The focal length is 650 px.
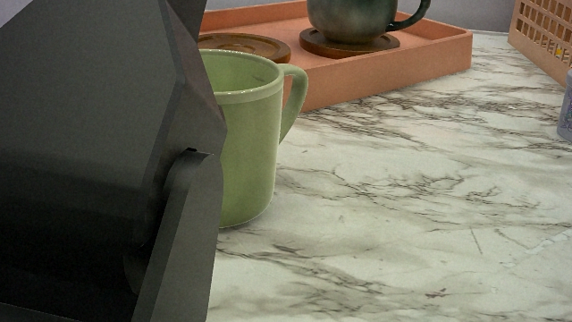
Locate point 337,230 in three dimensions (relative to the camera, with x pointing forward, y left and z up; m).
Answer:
(0.401, -0.032, -0.043)

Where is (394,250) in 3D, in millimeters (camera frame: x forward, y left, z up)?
(384, -64, -53)

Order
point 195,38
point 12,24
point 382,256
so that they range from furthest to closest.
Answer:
1. point 382,256
2. point 195,38
3. point 12,24

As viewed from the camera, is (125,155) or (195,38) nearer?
(125,155)

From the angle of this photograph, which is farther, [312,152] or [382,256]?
[312,152]

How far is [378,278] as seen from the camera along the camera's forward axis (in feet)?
1.172

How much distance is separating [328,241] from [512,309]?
0.359 feet

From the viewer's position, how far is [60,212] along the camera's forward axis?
17.3 cm

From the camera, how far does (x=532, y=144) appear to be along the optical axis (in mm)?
547

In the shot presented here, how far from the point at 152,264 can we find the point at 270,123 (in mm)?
213

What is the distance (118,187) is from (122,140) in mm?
13

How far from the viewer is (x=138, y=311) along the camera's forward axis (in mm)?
168

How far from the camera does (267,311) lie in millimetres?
326

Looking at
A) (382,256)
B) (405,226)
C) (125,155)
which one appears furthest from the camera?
(405,226)

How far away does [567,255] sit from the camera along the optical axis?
391 mm

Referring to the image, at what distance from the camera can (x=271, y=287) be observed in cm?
34.4

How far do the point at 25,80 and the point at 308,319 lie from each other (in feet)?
0.623

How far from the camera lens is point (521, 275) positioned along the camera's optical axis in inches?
14.49

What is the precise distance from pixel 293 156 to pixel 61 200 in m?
0.330

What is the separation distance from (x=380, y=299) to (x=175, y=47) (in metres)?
0.203

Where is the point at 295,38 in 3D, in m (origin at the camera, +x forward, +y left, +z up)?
(0.742, -0.011, 0.140)

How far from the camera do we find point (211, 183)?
0.646 feet

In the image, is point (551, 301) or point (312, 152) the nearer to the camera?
point (551, 301)
